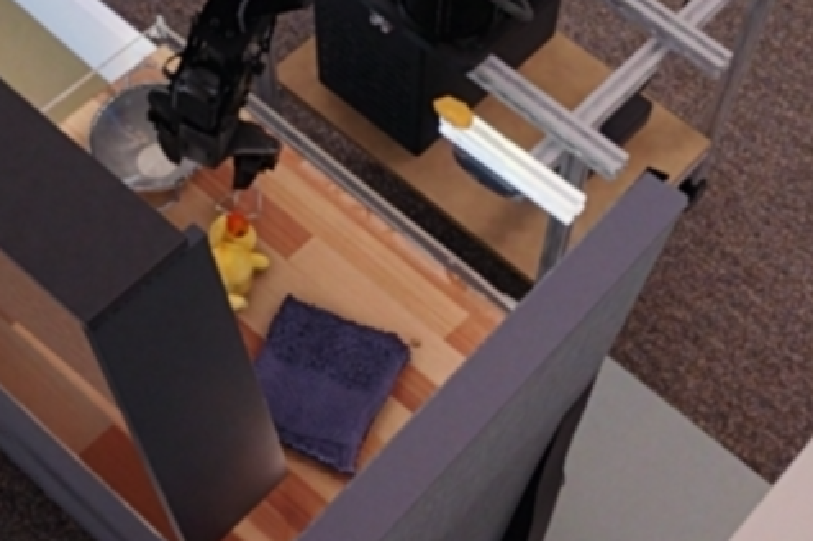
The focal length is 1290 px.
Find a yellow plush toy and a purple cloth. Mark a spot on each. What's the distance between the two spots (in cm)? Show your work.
Yellow plush toy: pixel (238, 248), depth ≈ 95.4 cm
Purple cloth: pixel (327, 351), depth ≈ 94.0 cm
Gap across the image ≈ 10.2 cm
Depth gap = 95.4 − 94.0 = 1.4 cm
Total distance = √(gap across the image² + depth gap²) = √(10.2² + 1.4²) = 10.3 cm
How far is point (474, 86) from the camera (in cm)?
144.8
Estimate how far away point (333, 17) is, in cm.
135.9
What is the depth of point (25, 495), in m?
1.434
